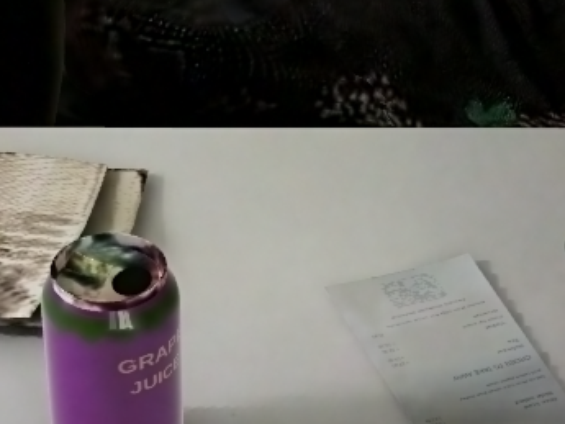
- 40 centimetres — is the purple soda can at x=113, y=298 closer than that to the camera? Return a boolean.
- False
- In terms of depth, which comes first from the camera: the point at x=554, y=236 or the point at x=77, y=66?
- The point at x=554, y=236.
- need distance the point at x=220, y=5 to the purple soda can at x=113, y=298
Report lengths in cm. Roughly is fine. Say it as you would aloud.
- Seventy-one centimetres.
- In this picture, how far from the camera is the point at x=351, y=336, in cm? Roughly is fine. Say it as you would aloud.
- One hundred three centimetres.
